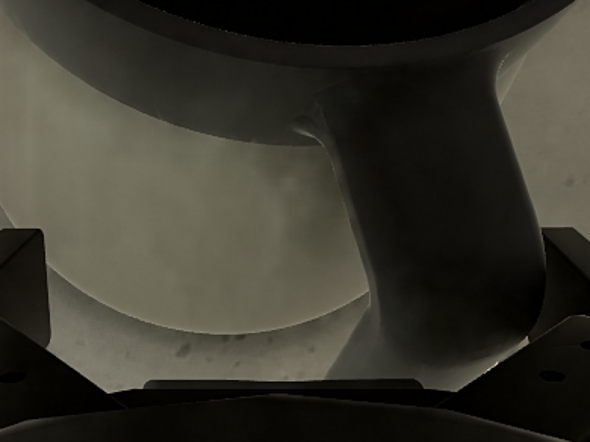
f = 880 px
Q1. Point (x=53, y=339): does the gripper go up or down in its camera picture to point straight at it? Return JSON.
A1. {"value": "down"}

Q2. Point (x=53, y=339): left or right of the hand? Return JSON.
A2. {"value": "left"}

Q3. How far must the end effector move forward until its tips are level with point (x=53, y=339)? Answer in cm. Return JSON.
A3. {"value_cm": 9.5}

